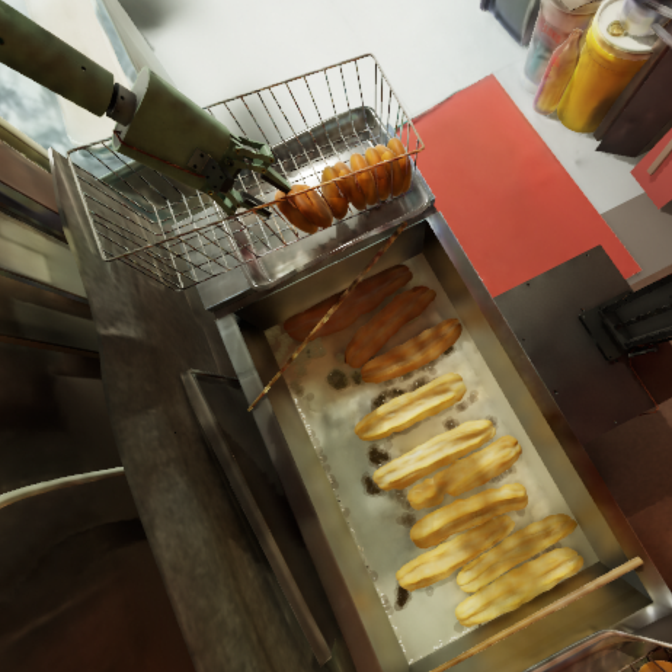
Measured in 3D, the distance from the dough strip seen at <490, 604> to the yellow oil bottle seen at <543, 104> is 201 cm.
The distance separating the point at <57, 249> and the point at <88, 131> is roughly 35 cm.
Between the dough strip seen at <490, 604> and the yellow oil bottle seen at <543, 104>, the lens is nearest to the dough strip.
